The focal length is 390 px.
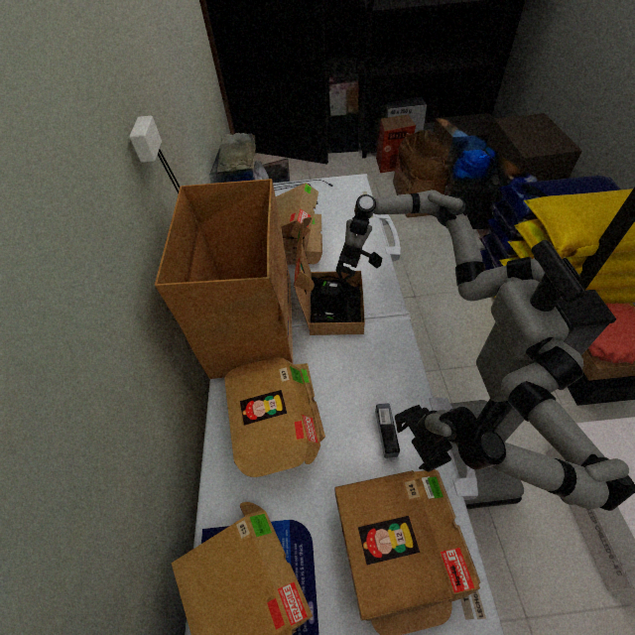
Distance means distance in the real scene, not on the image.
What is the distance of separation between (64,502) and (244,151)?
1.861 metres

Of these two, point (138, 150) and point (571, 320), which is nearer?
point (571, 320)

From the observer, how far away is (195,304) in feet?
3.422

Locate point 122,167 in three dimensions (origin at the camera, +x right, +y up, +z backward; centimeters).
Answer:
(-53.0, 40.9, -104.9)

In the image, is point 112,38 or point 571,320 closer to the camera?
point 571,320

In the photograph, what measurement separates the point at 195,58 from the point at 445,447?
2.226 meters

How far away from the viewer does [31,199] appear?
2.237 feet

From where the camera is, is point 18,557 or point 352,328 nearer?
point 18,557

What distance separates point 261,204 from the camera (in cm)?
133.5

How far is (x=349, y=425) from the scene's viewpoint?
48.07 inches

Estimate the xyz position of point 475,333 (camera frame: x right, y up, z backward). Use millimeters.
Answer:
(1013, -105, -2469)

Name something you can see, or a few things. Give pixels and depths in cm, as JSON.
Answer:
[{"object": "large open brown carton", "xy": [244, 273], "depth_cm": 158.5}, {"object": "brown box", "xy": [403, 537], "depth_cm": 89.7}, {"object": "black power bank", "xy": [382, 411], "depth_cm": 118.9}]

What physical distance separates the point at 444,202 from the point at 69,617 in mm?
1323

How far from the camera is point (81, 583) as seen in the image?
0.711 m

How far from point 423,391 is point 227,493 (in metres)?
0.684

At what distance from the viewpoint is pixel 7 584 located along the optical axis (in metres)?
0.552

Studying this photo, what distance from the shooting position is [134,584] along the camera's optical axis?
2.925 feet

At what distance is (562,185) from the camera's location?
2304 mm
